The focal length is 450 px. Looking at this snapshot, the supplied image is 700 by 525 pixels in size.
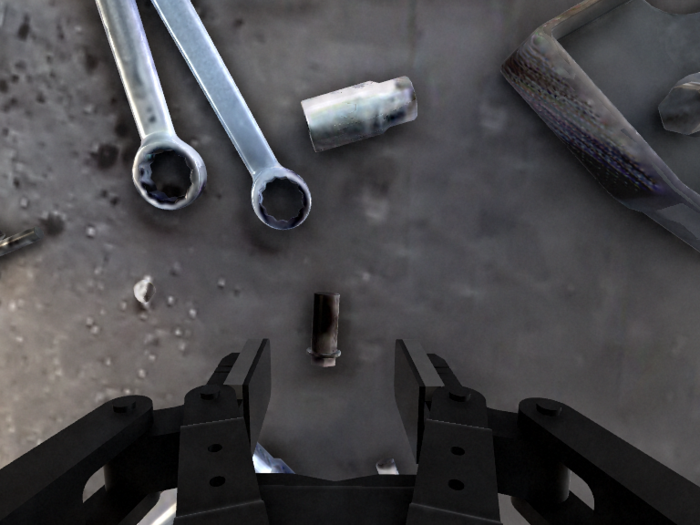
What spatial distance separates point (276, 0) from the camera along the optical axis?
18.3 centimetres

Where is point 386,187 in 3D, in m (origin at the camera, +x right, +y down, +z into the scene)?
(0.015, -0.032, 0.193)

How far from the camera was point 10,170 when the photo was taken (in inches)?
7.20

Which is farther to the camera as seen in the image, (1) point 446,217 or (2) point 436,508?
(1) point 446,217

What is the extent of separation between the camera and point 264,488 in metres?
0.076

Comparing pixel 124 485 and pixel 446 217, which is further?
pixel 446 217

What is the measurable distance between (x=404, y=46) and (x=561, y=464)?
16.1cm

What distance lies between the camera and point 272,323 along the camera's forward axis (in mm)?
196

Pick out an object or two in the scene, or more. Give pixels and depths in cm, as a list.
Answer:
- bolt (329, 315): 18.6 cm
- large silver wrench (200, 47): 17.6 cm
- socket (323, 119): 16.8 cm

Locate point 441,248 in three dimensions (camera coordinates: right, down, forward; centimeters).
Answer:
(3.9, -0.6, 19.7)

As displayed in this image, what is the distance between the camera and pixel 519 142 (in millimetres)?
194

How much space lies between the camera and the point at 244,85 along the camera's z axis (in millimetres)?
185

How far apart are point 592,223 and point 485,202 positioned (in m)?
0.047

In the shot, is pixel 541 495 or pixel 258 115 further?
pixel 258 115

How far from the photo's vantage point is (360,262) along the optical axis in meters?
0.195

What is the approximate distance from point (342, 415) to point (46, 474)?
0.457 feet

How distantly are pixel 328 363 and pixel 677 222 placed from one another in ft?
0.484

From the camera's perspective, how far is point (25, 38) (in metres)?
0.178
